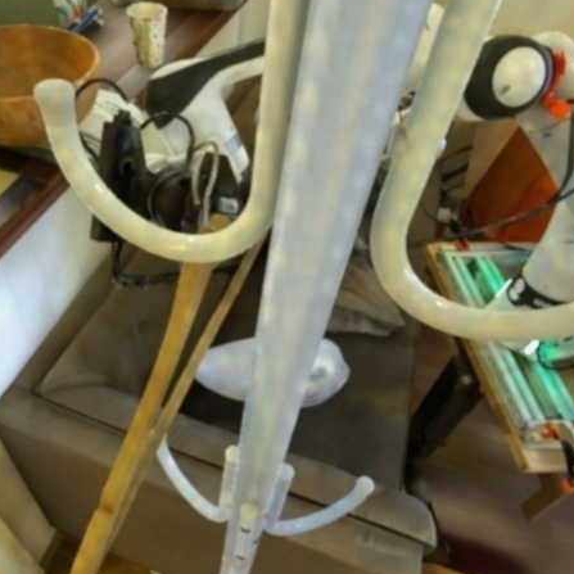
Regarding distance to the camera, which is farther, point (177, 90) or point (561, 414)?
point (561, 414)

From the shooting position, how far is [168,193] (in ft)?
1.763

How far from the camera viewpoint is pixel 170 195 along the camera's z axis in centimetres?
53.9

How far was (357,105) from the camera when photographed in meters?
0.174

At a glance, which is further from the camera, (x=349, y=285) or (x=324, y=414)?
(x=349, y=285)

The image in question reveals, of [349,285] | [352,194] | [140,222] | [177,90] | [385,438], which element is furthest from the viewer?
[349,285]

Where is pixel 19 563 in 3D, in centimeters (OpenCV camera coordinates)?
(-64.2, 66.2, 111.1)

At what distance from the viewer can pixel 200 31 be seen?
4.238ft

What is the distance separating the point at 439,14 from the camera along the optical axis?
2.238 ft

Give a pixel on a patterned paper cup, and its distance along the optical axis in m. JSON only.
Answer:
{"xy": [145, 41], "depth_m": 1.062}

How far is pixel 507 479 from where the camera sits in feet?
5.675

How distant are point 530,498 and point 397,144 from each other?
103.6 cm

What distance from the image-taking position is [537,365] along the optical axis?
1065 millimetres

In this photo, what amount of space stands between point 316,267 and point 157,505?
32.84 inches

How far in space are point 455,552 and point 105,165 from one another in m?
1.525

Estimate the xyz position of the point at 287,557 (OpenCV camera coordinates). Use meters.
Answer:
(-0.005, 0.484, 0.893)

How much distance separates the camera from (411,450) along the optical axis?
1.511 m

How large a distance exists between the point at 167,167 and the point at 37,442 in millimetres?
615
